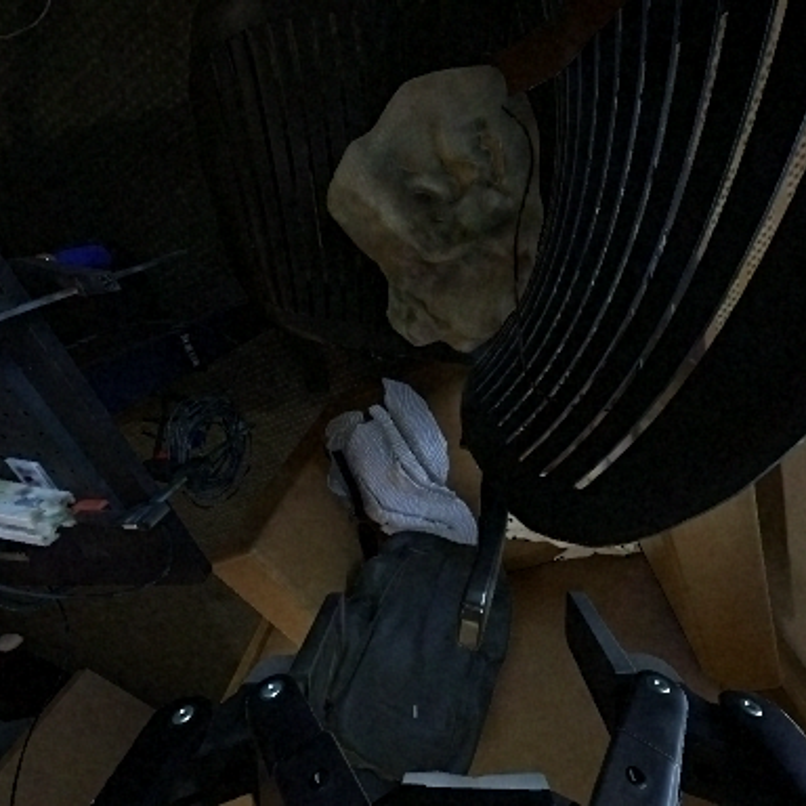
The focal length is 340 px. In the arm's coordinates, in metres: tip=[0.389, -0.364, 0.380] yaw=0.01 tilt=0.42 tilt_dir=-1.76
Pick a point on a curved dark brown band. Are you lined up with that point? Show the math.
Curved dark brown band: pixel (576, 28)
Spot straight below the gripper: (464, 330)
Offset right in the image ≈ 0.061 m
Offset up in the image ≈ 0.246 m
Image right, in the arm's axes = (cos(yaw), sin(yaw)) = (cos(0.01), sin(0.01)) = (1.000, 0.010)
Image up, in the arm's axes = (-sin(yaw), cos(yaw)) = (-0.010, 1.000)
Move = offset right · image right + offset up · image up = 0.061 · (1.000, 0.010) + 0.246 · (-0.010, 1.000) = (0.059, 0.247) m
New position = tip + move = (0.389, -0.364) + (0.059, 0.247) = (0.448, -0.117) m
Distance to move = √(0.059² + 0.247²) = 0.254 m
Lined up (within 0.02 m)? 0.254 ≥ 0.02, so no
